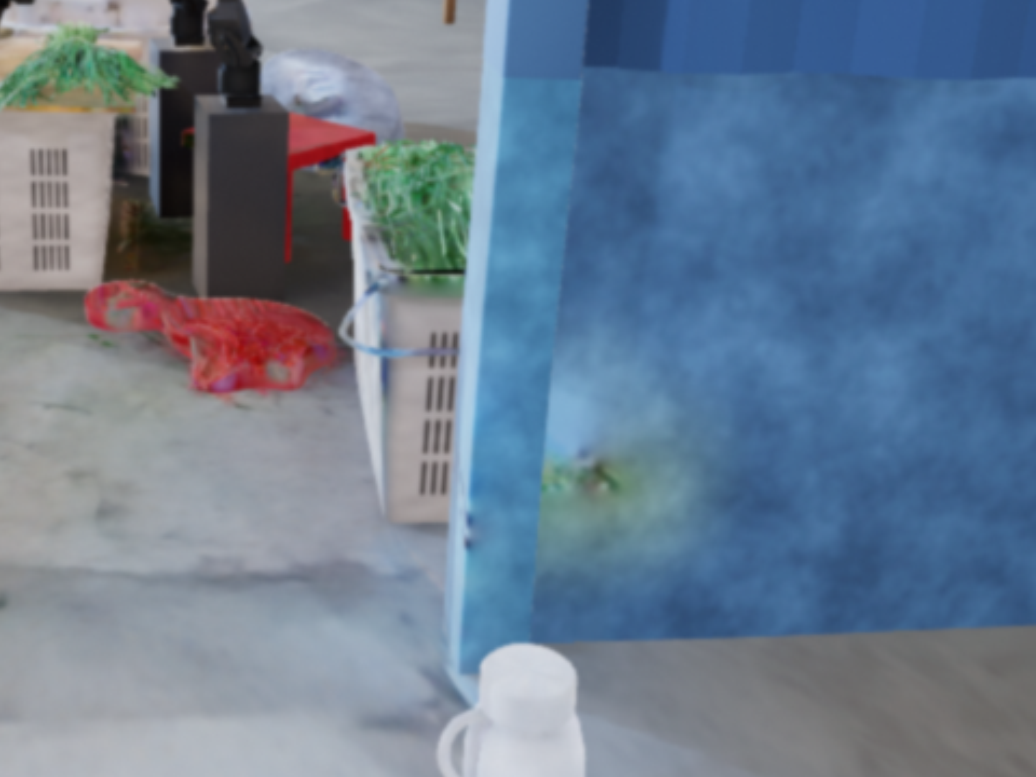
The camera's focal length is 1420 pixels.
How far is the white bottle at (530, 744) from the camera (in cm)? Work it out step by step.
Actual span ≈ 11.6 cm
Edges: (438, 744), (582, 744)
Span in the image = 582 − 438 = 144 px
Depth = focal length × actual span ÷ span in the image = 1420 × 11.6 ÷ 144 = 114.4 cm
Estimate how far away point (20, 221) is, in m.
2.499
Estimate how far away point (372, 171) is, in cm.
214.6
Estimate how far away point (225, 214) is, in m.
2.454
